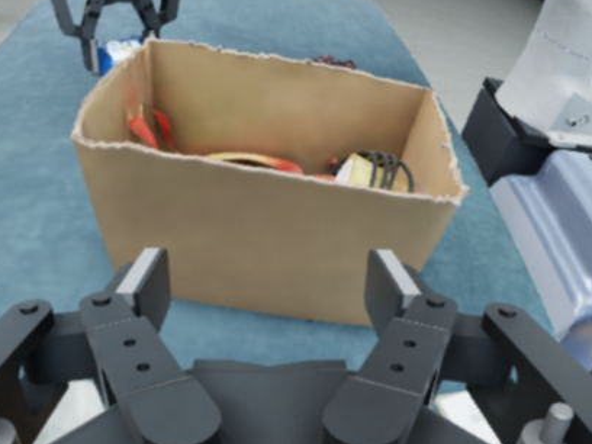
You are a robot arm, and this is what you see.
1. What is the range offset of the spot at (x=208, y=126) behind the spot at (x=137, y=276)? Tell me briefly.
Around 10.3 inches deeper.
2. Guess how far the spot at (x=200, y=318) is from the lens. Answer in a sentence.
I'd estimate 13.9 inches.
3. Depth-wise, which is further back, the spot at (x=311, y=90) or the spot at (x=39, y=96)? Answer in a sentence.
That's the spot at (x=39, y=96).
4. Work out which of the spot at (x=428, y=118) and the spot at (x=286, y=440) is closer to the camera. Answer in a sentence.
The spot at (x=286, y=440) is the nearer one.
